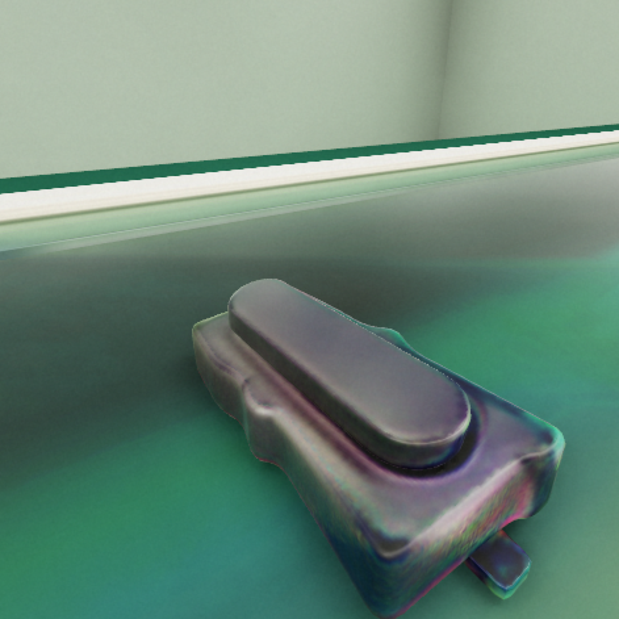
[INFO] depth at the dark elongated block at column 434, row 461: 62 millimeters
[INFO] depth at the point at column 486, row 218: 279 millimeters
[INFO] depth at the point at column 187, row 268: 218 millimeters
